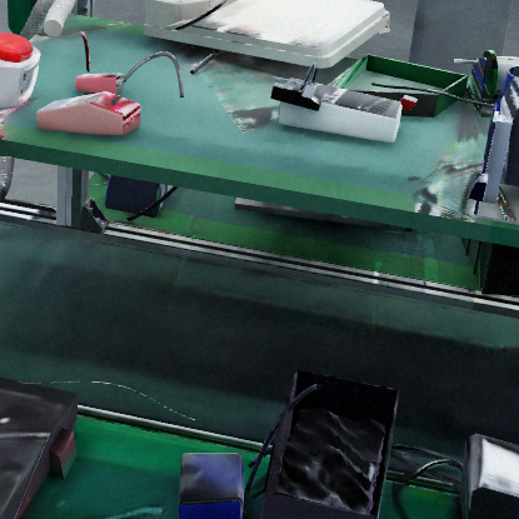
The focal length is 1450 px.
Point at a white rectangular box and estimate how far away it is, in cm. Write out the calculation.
Position in the image: (334, 101)
Edge pixels: (272, 89), (401, 111)
Size in pixels = sqrt((401 - 272)**2 + (111 - 89)**2) = 131 px
Real size ~ 16.3 cm
Depth = focal length * real size / size in pixels = 1450 * 16.3 / 131 = 180.4 cm
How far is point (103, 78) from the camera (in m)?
1.858
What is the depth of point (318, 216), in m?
2.383
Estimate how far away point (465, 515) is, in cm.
169.1
